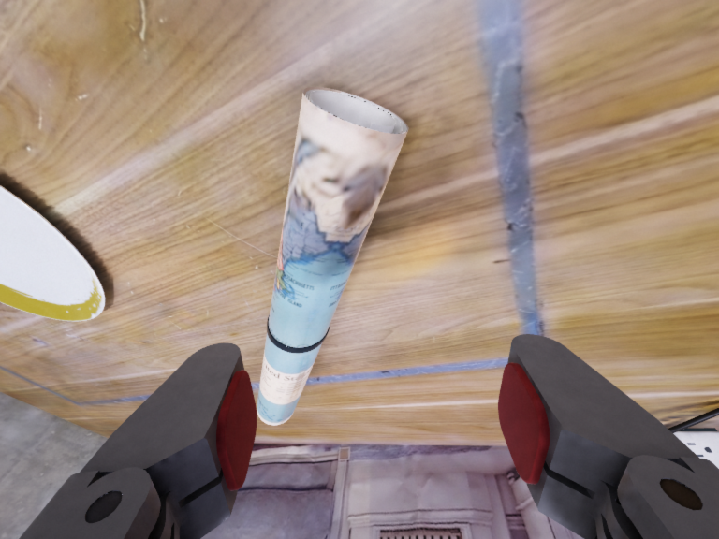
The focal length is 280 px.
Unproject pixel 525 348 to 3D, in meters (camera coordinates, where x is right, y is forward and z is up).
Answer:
(0.061, 0.104, -0.029)

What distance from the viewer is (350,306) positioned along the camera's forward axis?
31.7 cm

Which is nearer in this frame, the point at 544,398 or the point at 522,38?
the point at 544,398

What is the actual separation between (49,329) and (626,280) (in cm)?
78.1

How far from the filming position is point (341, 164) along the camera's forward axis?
5.96 inches

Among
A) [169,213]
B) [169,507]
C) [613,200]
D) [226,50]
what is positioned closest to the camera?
[169,507]

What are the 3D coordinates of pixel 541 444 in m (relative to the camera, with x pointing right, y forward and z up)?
(0.051, 0.079, -0.049)

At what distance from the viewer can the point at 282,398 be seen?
0.363 metres

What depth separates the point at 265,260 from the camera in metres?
0.289

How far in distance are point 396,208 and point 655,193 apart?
0.579 feet

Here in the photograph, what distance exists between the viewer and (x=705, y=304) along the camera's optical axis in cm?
24.6

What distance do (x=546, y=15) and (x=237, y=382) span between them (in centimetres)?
22.3

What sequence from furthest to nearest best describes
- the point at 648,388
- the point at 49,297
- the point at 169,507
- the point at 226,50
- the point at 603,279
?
the point at 49,297
the point at 648,388
the point at 603,279
the point at 226,50
the point at 169,507

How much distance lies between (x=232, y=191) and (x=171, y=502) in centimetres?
21.9

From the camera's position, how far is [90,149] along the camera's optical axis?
0.769 ft

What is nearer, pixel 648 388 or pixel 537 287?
pixel 537 287

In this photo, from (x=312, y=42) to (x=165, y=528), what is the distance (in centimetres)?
21.9

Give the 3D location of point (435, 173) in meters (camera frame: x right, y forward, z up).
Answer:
(0.056, 0.206, 0.070)

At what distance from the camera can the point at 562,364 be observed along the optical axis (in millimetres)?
95

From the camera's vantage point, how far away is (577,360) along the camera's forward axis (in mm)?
97

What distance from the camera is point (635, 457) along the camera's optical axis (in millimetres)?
64

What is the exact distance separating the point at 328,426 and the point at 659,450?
0.586 m

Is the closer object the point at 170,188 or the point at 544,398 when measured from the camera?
the point at 544,398
